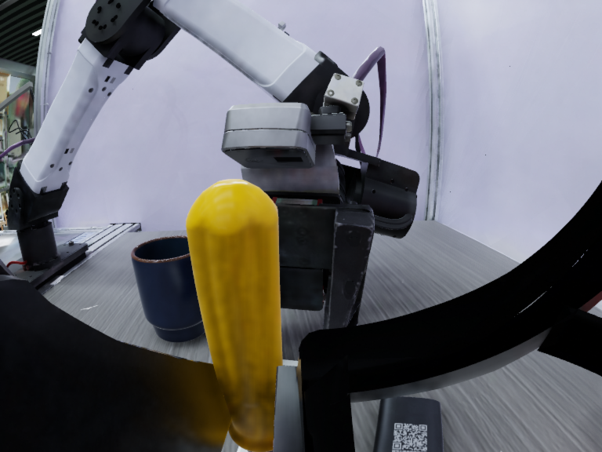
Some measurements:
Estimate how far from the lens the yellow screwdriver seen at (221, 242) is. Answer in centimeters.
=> 4.1 cm.
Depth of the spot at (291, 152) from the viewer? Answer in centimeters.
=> 12.8 cm.
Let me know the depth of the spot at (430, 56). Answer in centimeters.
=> 58.8 cm.
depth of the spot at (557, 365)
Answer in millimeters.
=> 155 mm.
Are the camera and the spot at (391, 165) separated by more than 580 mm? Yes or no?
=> No.
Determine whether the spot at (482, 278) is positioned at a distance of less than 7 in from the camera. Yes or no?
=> No.
